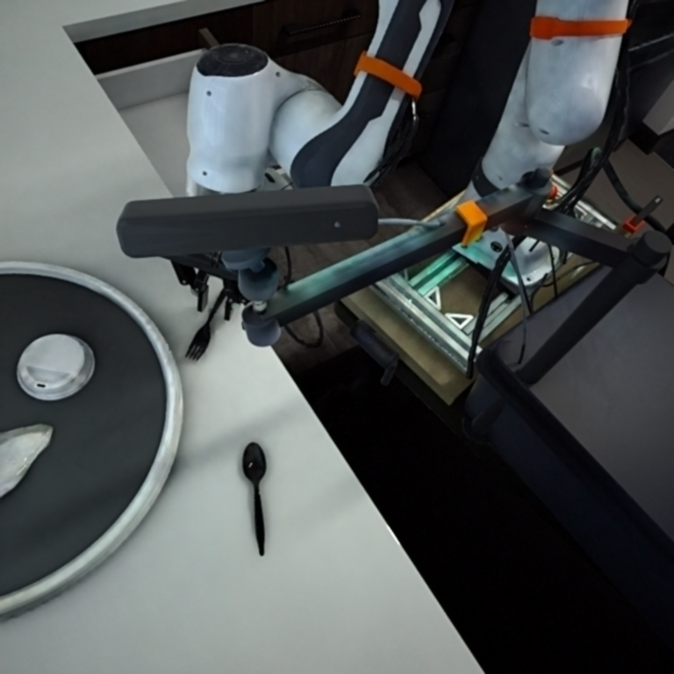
Question: The black plastic fork located at (x=204, y=335) is it farther from camera than pixel (x=352, y=610)?
a. No
b. Yes
Answer: b

Question: distance from camera to the white cup lid located at (x=37, y=369)?
a. 41.4 inches
b. 27.6 inches
c. 18.5 inches
Answer: b

Question: Along the camera's optical axis, how much farther is the black spoon located at (x=254, y=463) than pixel (x=467, y=212)?
a. 27.5 inches
b. 15.1 inches
c. 4.5 inches
d. 8.2 inches
Answer: d

Question: Give the depth of pixel (x=556, y=613) relative to the camera.
a. 32.6 inches
b. 107.9 inches
c. 59.3 inches
Answer: c

Question: Say how much deeper pixel (x=419, y=140) sits than pixel (x=521, y=598).
a. 35.9 inches
b. 24.0 inches
Answer: b

Question: What's the distance from my viewpoint to pixel (x=146, y=123)?
a. 65.9 inches
b. 92.4 inches
c. 47.0 inches
Answer: c

